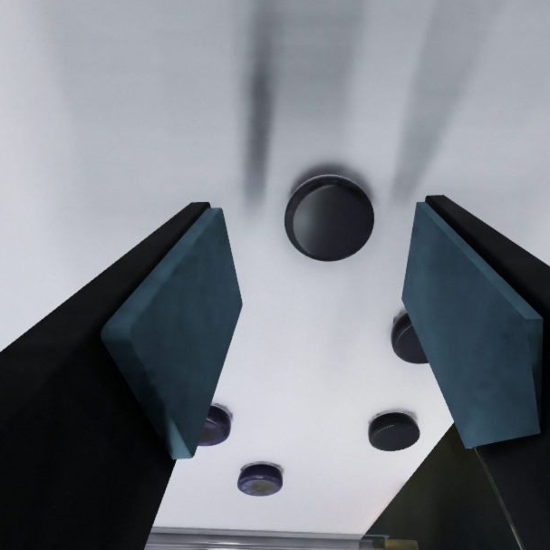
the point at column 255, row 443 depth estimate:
19.9 centimeters
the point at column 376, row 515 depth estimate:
25.7 centimeters
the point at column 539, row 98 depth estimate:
7.0 centimeters
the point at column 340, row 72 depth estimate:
7.6 centimeters
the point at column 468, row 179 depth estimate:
8.7 centimeters
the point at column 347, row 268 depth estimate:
11.4 centimeters
